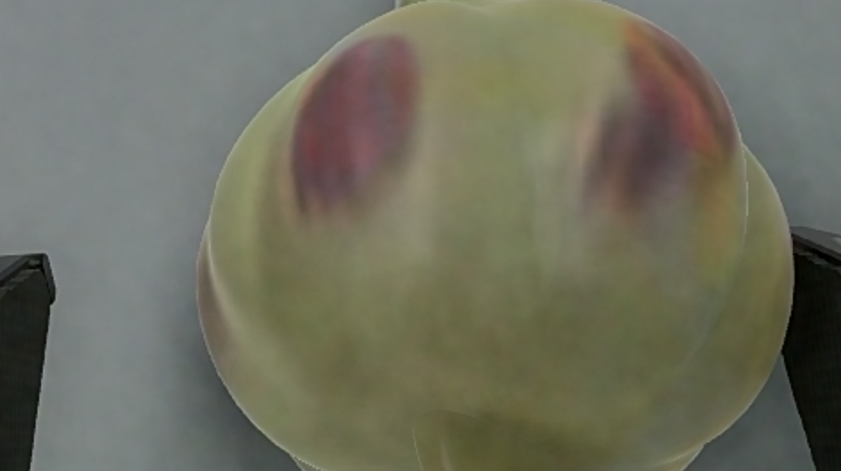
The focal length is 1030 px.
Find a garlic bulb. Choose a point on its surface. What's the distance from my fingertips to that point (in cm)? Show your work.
Where the fingertips would meet: pixel (415, 266), depth ≈ 11.1 cm
Garlic bulb: pixel (509, 366), depth ≈ 9.0 cm
Forward = object depth − fingertip depth = 9.0 − 11.1 = -2.1 cm
Right of the fingertips ≈ 0.8 cm
Down from the fingertips ≈ 0.9 cm
Total distance = √(forward² + right² + down²) = √((-2.1)² + 0.8² + 0.9²) = 2.4 cm
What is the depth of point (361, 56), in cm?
9.3
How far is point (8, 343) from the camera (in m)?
0.093
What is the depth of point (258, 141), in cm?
9.7
